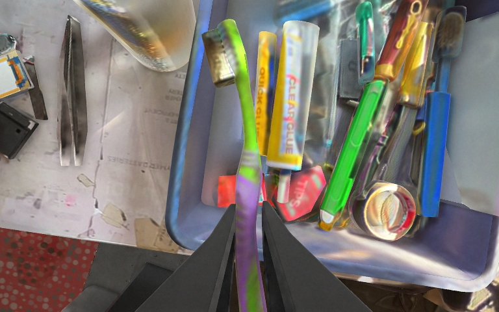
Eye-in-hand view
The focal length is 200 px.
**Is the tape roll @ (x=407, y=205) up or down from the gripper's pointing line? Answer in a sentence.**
You'd move down.

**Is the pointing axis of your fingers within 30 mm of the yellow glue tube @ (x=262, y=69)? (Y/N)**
N

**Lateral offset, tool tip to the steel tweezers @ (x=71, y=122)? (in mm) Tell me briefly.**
For the steel tweezers @ (x=71, y=122): 174 mm left.

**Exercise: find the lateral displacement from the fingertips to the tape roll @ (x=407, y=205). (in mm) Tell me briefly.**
From here, 149 mm right.

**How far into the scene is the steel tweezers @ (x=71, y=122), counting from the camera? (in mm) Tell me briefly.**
Estimated at 198 mm.

